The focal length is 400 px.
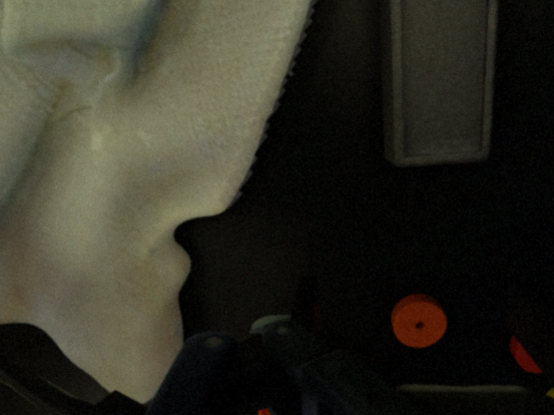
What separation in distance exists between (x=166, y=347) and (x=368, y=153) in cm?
16.3

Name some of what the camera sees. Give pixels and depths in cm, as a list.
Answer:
- orange disc (423, 314): 23.5 cm
- grey rectangular slab (439, 33): 17.5 cm

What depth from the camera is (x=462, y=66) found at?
0.18m

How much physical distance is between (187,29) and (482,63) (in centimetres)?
14.1

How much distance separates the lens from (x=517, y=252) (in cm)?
22.7

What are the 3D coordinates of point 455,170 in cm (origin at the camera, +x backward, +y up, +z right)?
(-21.8, 2.2, 10.4)

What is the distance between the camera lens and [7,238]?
0.807 ft

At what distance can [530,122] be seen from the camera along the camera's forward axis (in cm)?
20.4

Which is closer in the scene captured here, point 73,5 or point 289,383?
point 289,383

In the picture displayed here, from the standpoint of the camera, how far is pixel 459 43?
0.574ft

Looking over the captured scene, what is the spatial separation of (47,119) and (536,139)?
25.9cm

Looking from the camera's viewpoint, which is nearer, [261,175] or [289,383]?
[289,383]

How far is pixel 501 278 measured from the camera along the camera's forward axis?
23.3 centimetres

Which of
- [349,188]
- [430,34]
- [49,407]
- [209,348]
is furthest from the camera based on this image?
[349,188]

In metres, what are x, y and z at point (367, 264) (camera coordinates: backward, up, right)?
(-0.243, -0.036, 0.058)

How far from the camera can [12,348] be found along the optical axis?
0.969 feet

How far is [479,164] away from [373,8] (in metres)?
0.10

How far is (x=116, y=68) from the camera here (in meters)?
0.20
